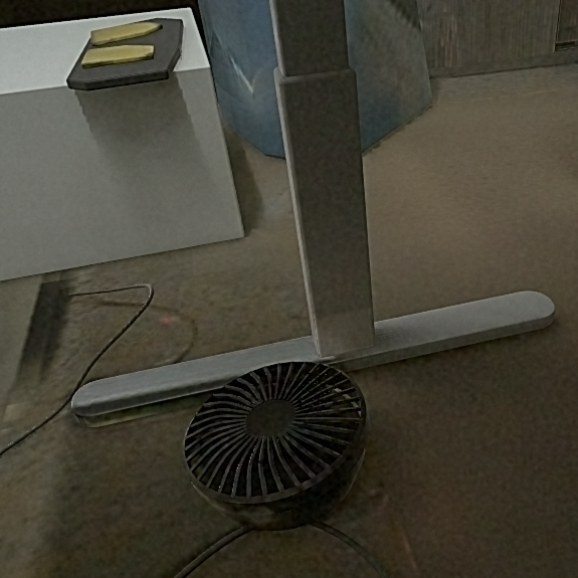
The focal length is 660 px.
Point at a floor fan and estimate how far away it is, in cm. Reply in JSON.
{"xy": [237, 447], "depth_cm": 69.6}
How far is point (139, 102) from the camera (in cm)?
102.8
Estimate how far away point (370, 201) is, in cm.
130.8
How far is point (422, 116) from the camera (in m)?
1.665
